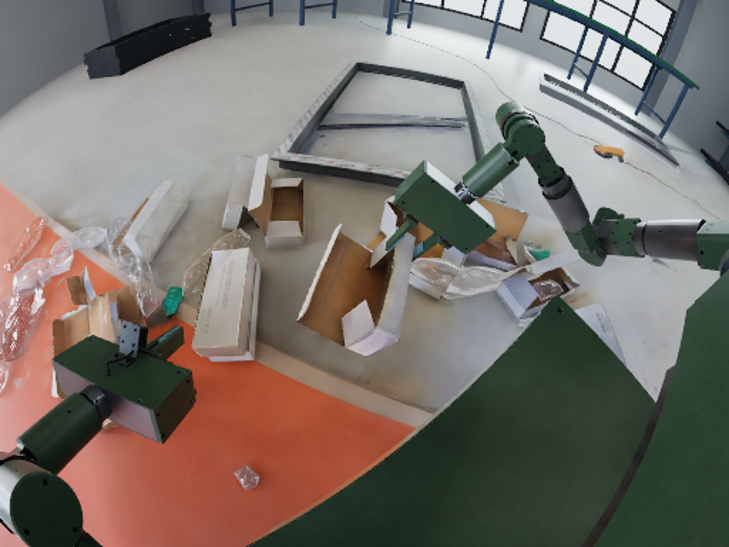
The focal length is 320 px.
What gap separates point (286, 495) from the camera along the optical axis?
429 millimetres

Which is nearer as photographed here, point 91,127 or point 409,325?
point 409,325

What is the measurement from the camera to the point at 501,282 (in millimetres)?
694

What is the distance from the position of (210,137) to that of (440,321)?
106.6cm

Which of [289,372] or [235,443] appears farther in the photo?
[289,372]

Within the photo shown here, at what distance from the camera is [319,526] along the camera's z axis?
22.4 cm

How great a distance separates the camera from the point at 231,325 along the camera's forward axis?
51.5cm

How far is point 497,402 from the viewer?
311 millimetres

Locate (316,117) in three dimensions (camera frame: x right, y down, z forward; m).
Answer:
(-0.183, -0.597, 1.113)

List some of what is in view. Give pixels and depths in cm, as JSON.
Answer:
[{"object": "white cardboard box", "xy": [251, 351], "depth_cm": 55.3}, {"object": "open cardboard box", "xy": [368, 281], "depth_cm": 58.9}]

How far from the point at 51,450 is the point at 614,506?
1.195ft

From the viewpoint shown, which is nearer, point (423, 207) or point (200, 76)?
point (423, 207)

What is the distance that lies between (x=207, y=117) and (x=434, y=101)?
109.1 cm

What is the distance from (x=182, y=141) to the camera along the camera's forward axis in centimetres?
104.1

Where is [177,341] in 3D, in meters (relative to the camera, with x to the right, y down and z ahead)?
(-0.239, 0.086, 0.352)

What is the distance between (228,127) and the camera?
1111 mm

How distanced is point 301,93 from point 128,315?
4.138 ft

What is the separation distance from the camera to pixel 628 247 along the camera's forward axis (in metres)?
0.44
